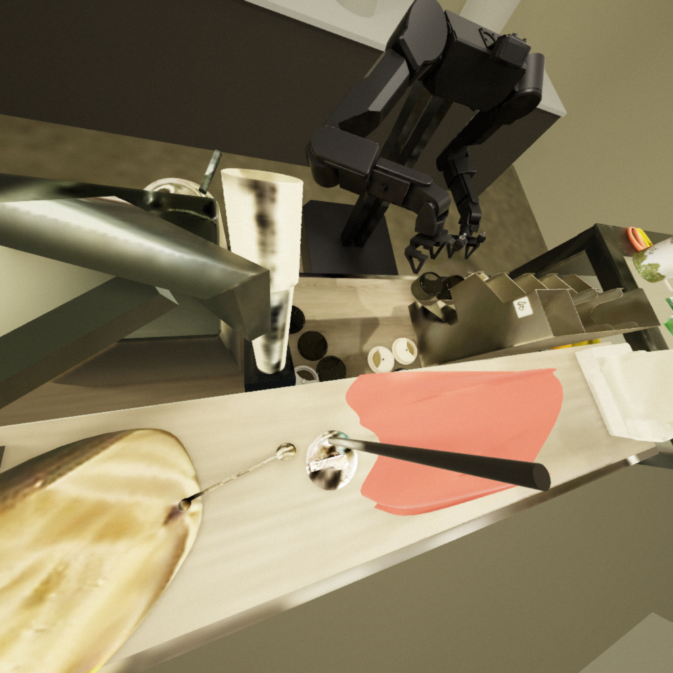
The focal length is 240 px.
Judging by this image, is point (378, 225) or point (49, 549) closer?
point (49, 549)

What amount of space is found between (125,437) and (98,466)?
0.035 meters

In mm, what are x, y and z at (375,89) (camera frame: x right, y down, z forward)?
(98, -620, 598)

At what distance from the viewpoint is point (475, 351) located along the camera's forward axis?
618 mm

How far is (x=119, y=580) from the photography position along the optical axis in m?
0.249

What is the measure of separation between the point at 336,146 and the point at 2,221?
0.637 m

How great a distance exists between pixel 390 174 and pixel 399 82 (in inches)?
9.48

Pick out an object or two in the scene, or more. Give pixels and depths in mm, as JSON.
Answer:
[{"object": "red sheet", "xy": [435, 457], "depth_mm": 151}, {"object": "metal container", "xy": [484, 332], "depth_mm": 590}, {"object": "black lid", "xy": [313, 345], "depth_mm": 713}]

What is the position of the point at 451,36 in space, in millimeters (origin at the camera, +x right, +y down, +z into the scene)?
(289, -753, 598)

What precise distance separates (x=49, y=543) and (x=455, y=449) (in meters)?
0.406

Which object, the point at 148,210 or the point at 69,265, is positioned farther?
the point at 148,210

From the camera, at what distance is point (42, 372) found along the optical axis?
182mm

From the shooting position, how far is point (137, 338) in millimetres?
283

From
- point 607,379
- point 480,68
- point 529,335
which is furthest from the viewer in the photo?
point 480,68

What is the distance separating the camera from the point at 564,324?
0.519 m

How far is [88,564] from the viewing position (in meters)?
0.242

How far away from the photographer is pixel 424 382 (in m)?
0.197

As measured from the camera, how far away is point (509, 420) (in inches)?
7.53
